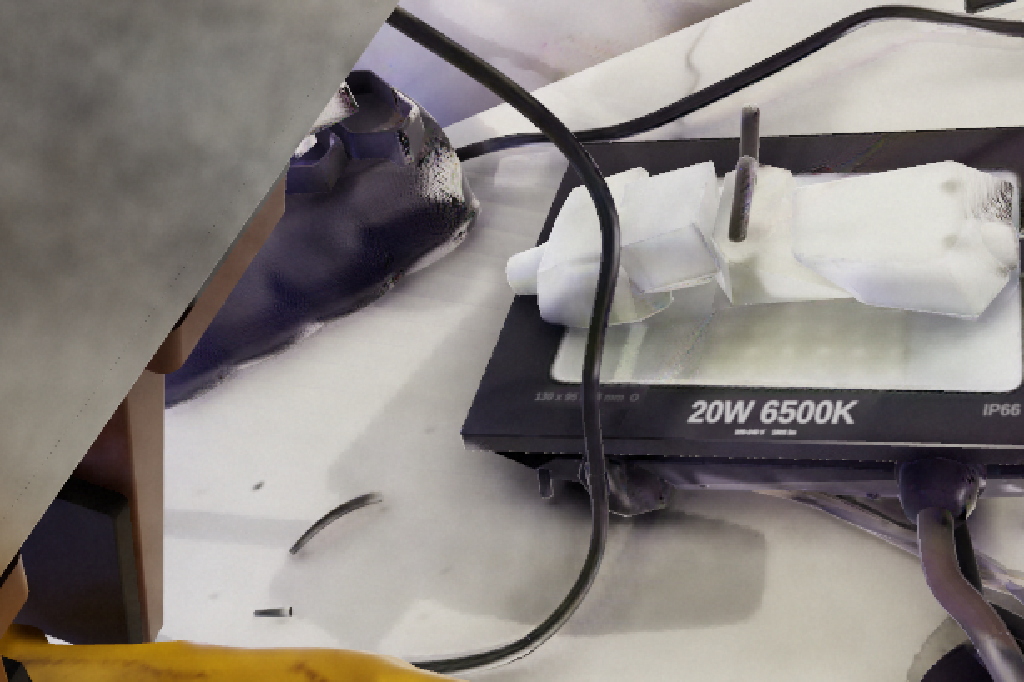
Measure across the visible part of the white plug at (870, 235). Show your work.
Physical span ≈ 5.8 cm
Opposite edges: (720, 198), (1012, 270)
Span in the image = √((1012 - 720)² + (270 - 198)²) = 301 px
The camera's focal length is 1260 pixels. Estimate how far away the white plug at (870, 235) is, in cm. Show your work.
Depth = focal length · physical span / span in the image = 1260 · 5.8 / 301 = 24.3 cm
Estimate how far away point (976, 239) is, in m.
0.238
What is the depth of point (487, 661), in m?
0.226
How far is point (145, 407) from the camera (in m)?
0.133
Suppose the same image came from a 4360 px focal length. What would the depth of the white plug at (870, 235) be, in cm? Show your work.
Depth = focal length · physical span / span in the image = 4360 · 5.8 / 301 = 84.0 cm
